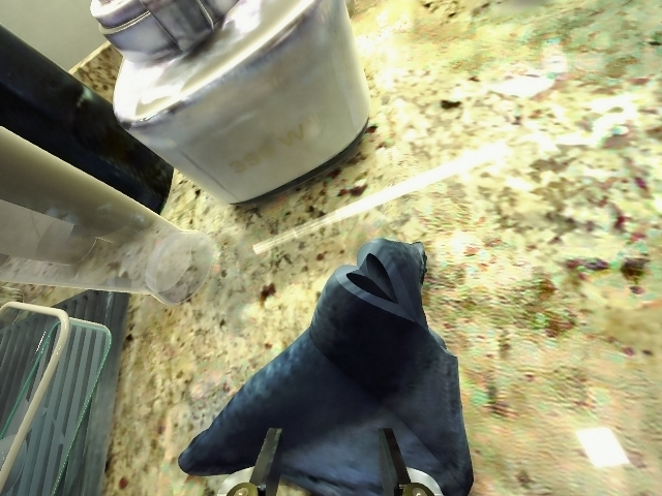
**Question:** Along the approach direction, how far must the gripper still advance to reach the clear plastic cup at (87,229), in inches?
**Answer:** Still 1.0 inches.

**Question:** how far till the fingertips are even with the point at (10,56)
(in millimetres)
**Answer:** Estimated 66 millimetres.

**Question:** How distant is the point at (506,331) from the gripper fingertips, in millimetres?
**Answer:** About 127 millimetres.

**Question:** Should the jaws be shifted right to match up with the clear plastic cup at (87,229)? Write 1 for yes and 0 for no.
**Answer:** 0

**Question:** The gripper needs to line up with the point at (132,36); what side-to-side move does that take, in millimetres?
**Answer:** Close to 145 millimetres left.

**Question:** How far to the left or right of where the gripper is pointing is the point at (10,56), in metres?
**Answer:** 0.299 metres left.

